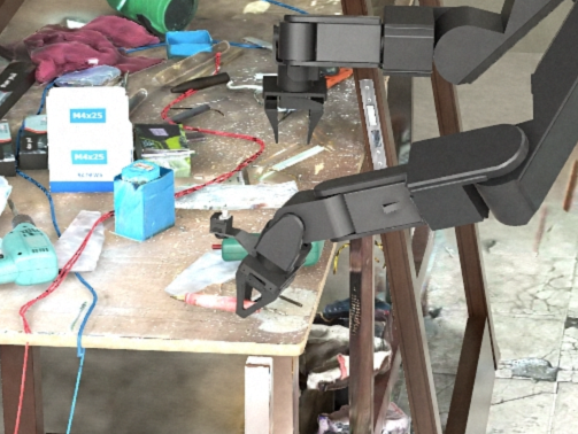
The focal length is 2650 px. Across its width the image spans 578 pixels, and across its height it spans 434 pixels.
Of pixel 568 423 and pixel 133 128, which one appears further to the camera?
pixel 568 423

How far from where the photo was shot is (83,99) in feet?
13.434

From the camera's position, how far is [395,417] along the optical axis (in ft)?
16.678

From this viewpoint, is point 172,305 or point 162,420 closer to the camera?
point 172,305

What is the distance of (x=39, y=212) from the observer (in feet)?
13.406

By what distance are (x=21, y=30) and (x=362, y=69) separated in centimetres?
85.2

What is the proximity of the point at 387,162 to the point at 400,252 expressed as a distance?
16.1 centimetres

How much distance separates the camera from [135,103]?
446.5 cm

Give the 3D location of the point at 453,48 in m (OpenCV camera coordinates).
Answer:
(0.251, -0.258, 4.069)

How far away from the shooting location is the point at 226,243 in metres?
3.879

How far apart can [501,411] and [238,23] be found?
0.968 metres

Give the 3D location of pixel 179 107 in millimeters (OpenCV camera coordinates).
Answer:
(-185, -186, 4488)

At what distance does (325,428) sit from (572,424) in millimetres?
522

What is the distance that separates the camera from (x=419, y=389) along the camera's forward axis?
176.29 inches

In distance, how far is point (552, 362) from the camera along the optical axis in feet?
17.794

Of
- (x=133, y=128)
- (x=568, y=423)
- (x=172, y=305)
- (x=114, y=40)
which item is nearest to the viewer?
(x=172, y=305)

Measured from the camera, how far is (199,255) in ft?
12.920
